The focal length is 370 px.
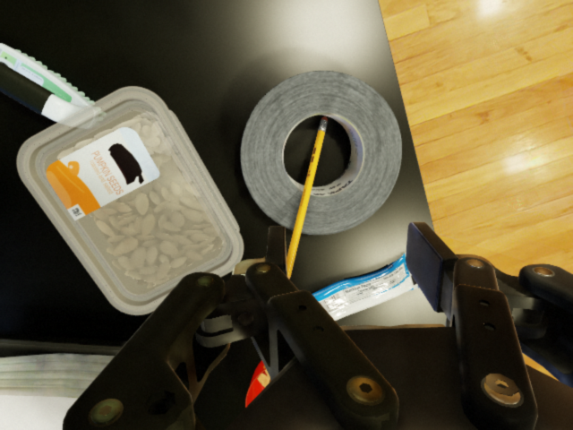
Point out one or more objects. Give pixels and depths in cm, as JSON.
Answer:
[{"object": "tape roll", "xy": [333, 205], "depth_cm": 36.2}, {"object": "clear plastic container", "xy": [100, 165], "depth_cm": 32.0}, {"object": "pencil", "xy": [305, 198], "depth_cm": 34.9}]

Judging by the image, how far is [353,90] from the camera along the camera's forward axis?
0.338 metres

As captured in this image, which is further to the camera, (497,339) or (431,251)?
(431,251)

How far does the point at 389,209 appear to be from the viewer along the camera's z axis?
1.373 feet

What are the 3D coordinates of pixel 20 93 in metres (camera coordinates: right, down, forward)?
(-0.220, -0.100, 0.303)

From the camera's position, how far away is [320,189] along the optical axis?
39.1cm

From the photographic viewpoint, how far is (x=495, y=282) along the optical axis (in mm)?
109

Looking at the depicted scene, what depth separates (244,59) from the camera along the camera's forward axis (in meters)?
0.369

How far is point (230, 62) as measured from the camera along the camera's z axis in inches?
14.50

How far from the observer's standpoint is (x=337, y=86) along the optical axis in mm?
336

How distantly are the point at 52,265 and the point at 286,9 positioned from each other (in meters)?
0.369

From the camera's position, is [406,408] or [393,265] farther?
[393,265]

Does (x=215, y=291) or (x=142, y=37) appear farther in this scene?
(x=142, y=37)

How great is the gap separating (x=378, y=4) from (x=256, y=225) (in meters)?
0.257

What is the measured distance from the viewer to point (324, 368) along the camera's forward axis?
7.3cm

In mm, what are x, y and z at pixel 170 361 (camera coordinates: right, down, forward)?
(-27, 35, 87)

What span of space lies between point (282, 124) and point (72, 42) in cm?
21.9

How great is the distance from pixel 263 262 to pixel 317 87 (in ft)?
0.829
